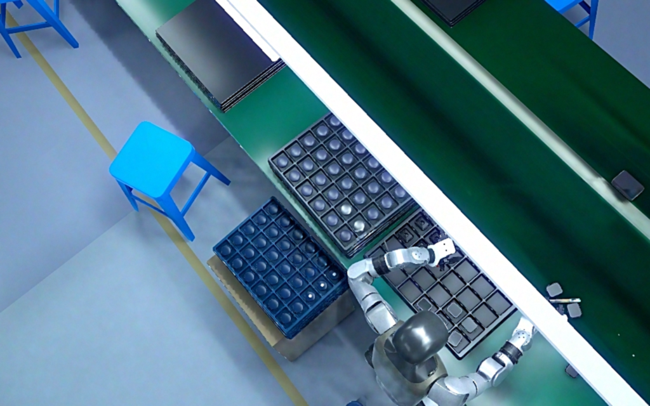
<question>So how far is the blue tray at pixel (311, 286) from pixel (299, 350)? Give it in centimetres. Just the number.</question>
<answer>51</answer>
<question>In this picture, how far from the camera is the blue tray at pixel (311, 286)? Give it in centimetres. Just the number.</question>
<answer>260</answer>
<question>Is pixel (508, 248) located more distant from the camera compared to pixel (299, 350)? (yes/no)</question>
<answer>no</answer>
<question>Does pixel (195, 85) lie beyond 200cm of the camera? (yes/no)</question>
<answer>yes</answer>
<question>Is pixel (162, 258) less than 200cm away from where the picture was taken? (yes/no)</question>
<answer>no</answer>
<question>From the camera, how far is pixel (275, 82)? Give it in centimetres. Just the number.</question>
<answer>268</answer>
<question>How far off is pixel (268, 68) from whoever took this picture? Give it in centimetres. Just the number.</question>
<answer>263</answer>
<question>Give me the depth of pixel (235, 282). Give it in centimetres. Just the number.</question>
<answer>275</answer>
